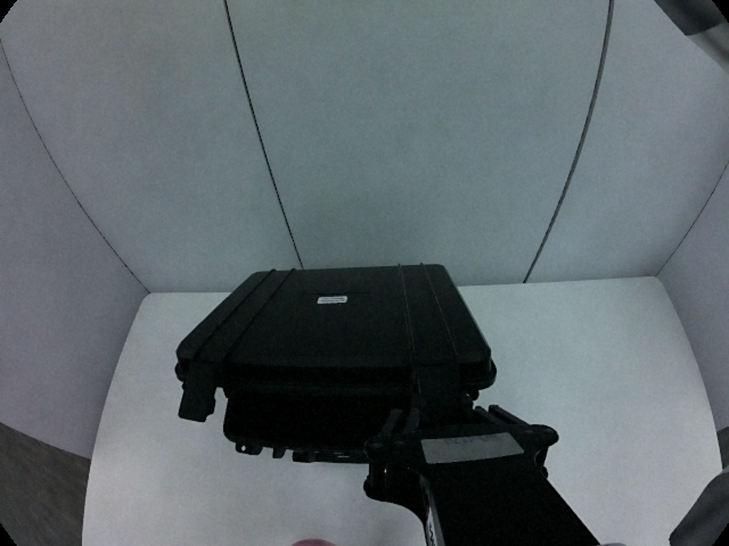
camera distance: the black box @ (366, 356) less than point (518, 71)? Return a boolean.

true

Which of point (115, 247) and point (401, 445) is at the greater distance from the camera?

point (115, 247)

The black box @ (366, 356) to point (112, 468), how far?

53.8 cm

what depth is point (112, 468) at

32.3 cm

depth from camera for point (209, 407)

18.2 cm

Between point (319, 50) and point (115, 247), how far is it?

54.0 cm

So how far away from us is point (379, 489) in this picture?

11.0 cm

Say the depth of point (319, 50).

24.6 cm

